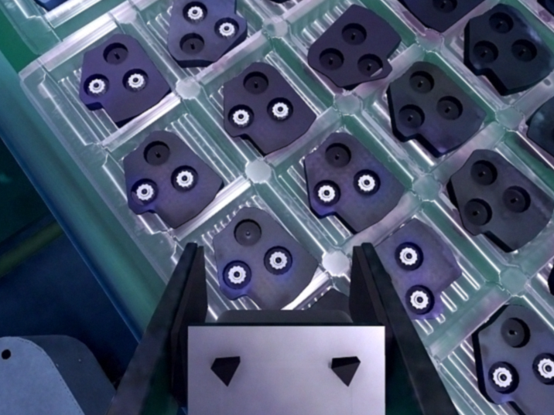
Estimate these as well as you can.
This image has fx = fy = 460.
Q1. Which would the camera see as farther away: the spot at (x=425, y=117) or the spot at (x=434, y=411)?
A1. Farther: the spot at (x=425, y=117)

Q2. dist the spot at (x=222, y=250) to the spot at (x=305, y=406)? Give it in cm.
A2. It comes to 15 centimeters.

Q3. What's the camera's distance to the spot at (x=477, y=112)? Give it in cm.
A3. Roughly 23 centimeters from the viewpoint.

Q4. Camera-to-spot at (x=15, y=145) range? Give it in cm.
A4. 24 centimeters from the camera.

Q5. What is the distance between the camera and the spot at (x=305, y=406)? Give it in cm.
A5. Its depth is about 6 centimeters.

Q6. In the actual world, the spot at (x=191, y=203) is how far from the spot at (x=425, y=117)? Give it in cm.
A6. About 12 centimeters.

